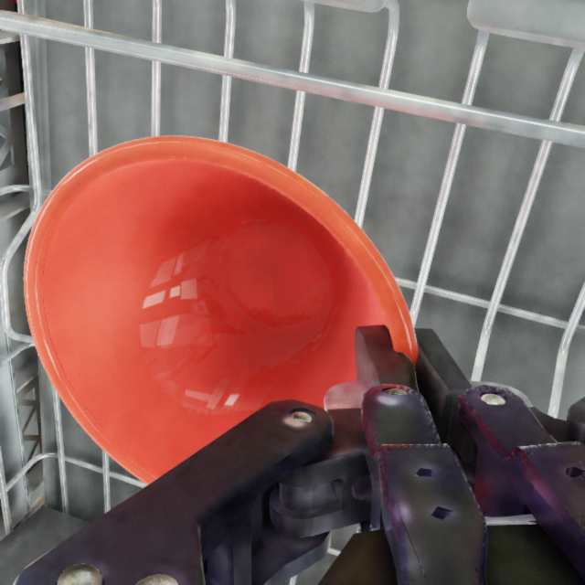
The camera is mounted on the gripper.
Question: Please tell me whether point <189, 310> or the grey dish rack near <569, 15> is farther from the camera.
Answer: point <189, 310>

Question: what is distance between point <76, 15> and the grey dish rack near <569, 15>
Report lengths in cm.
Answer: 22.9 centimeters

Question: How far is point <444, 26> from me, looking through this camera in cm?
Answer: 24.9 centimeters

